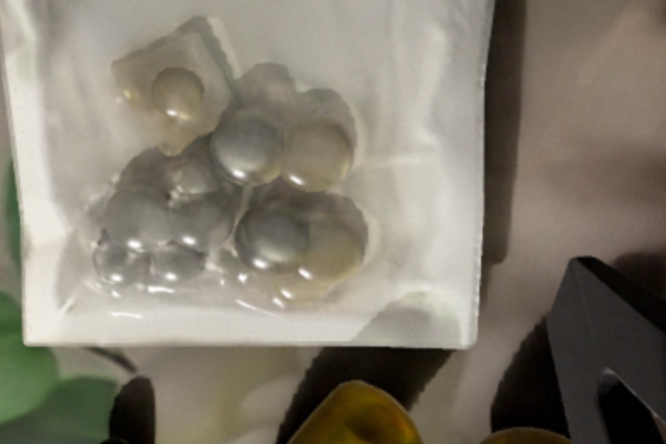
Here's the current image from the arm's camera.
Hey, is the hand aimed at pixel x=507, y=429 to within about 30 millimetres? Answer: No
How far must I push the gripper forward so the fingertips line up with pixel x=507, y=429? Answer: 5 millimetres
